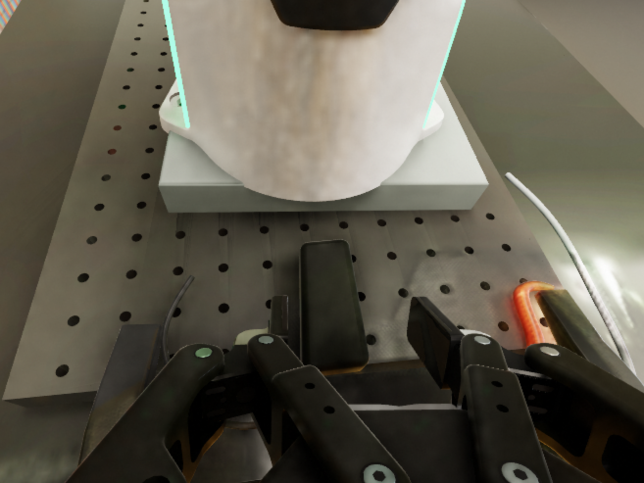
the surface at (x=62, y=353) distance from lens (inches) ... 6.8
approach-axis distance from the jaw tips to the surface at (x=329, y=289) (inches) ... 0.8
delta to the surface at (x=209, y=240) (gripper frame) (inches) ... 2.9 to the left; 0.7 up; 2.3 forward
